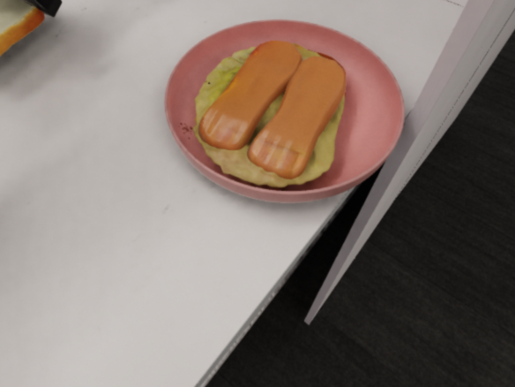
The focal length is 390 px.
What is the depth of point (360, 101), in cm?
37.7
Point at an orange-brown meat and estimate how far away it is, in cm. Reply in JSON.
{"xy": [294, 151], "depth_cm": 30.6}
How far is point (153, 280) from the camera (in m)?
0.282
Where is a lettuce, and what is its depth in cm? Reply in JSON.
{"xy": [323, 146], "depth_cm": 31.5}
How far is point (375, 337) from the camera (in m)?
0.930
